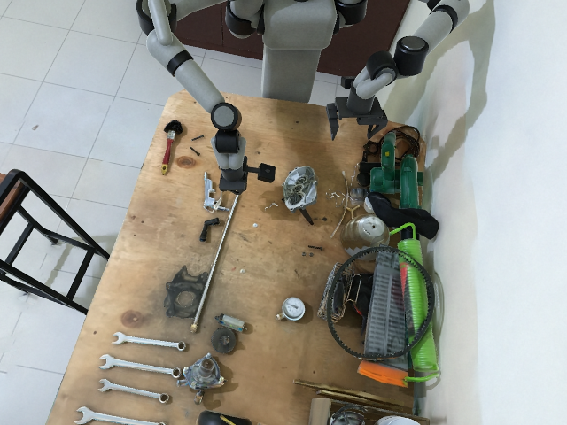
[INFO] camera-to-spot at pixel column 305, row 195 distance: 45.3 inches
[INFO] the metal casting at pixel column 301, row 183 or the spot at pixel column 174, row 57 nearer camera: the spot at pixel column 174, row 57
[INFO] the spot at pixel column 384, row 310 camera distance: 40.5 inches
[INFO] depth at the spot at pixel column 167, row 150: 49.7 inches
